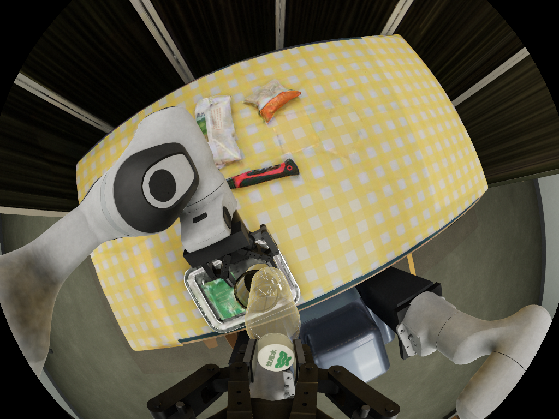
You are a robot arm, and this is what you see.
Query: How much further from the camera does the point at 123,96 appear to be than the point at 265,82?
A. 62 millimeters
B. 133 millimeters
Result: B.
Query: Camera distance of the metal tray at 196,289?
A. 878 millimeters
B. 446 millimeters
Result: B.
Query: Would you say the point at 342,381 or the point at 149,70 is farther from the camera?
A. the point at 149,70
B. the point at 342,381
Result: A.
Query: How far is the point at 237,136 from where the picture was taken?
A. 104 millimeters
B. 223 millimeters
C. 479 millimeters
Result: C.
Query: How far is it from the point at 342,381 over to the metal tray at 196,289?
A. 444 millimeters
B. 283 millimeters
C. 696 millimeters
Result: A.
